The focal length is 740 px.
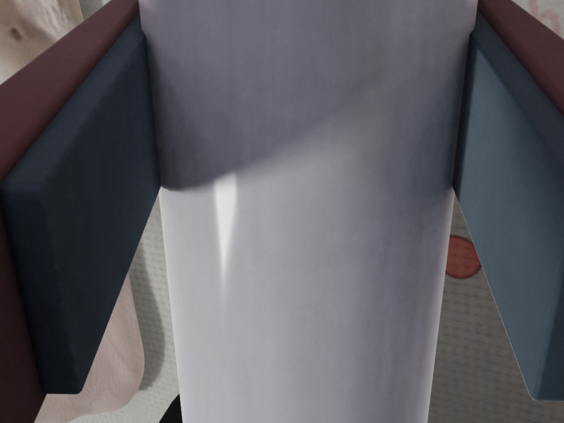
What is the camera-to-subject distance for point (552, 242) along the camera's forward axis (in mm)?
55

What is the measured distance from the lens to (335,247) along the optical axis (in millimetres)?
84

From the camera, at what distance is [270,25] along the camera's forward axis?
0.236ft

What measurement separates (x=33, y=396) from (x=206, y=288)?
0.118ft

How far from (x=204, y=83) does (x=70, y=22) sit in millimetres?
394

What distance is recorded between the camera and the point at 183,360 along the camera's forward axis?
0.106m

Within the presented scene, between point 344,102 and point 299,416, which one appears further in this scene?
point 299,416

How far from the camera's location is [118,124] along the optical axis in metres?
0.072

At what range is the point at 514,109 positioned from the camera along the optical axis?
6.5 centimetres

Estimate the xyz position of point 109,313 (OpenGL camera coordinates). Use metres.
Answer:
(-0.016, -0.010, -0.069)

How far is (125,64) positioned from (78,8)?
1.303 feet

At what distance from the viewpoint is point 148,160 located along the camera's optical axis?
0.086 metres

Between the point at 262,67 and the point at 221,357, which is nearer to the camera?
the point at 262,67

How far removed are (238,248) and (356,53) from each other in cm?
2.7

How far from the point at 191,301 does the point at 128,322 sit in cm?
47.7

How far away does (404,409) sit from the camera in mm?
103

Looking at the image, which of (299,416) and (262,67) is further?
(299,416)

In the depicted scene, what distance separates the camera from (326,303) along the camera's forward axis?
8.8 cm

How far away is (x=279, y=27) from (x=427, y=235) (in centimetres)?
3.3

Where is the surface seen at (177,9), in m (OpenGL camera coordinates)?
(-0.011, 0.021, -0.076)

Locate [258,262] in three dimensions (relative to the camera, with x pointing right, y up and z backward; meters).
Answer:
(-0.003, -0.006, -0.086)
